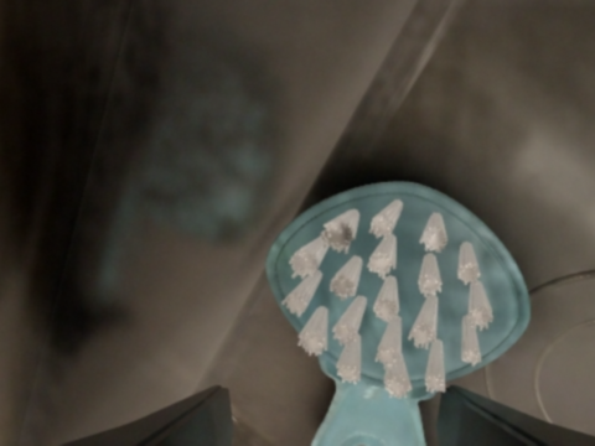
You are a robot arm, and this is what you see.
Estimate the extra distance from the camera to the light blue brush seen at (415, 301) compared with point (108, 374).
About 21 millimetres
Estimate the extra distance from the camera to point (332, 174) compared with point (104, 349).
About 43 millimetres
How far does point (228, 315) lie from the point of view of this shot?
About 146 millimetres
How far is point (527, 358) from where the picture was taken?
About 127 millimetres
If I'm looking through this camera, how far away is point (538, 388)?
About 130 millimetres
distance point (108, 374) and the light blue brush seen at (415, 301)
About 50 millimetres
